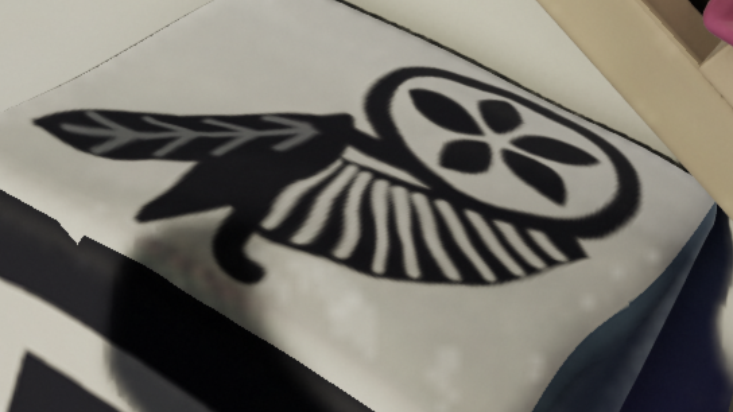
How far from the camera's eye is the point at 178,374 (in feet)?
0.458

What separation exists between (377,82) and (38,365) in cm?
6.3

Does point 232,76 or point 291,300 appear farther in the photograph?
point 232,76

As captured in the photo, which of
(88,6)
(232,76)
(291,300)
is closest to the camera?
(291,300)

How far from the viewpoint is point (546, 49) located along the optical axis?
19.0 centimetres

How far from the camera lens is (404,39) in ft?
0.633

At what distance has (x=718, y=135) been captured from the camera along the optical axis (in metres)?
0.126

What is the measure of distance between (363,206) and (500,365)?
2.8 centimetres

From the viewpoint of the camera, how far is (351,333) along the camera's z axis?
0.136 metres

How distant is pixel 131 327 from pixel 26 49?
0.399 ft

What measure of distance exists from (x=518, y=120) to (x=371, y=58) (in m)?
0.024

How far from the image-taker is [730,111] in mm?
124

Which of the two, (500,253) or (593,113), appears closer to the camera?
(500,253)

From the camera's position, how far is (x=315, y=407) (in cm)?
13.3

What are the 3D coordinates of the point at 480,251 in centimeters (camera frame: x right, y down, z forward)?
(1.4, 0.5, 15.2)

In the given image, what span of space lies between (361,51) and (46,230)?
0.203 feet

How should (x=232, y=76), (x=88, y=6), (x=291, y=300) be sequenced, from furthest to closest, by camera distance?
(x=88, y=6)
(x=232, y=76)
(x=291, y=300)

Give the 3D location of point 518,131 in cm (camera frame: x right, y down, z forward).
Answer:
(2.2, -1.1, 17.7)

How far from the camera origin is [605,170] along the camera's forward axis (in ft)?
0.573

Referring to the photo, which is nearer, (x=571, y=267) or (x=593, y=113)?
(x=571, y=267)

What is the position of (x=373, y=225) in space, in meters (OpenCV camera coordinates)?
(0.001, 0.002, 0.151)

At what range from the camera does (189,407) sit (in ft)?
0.459
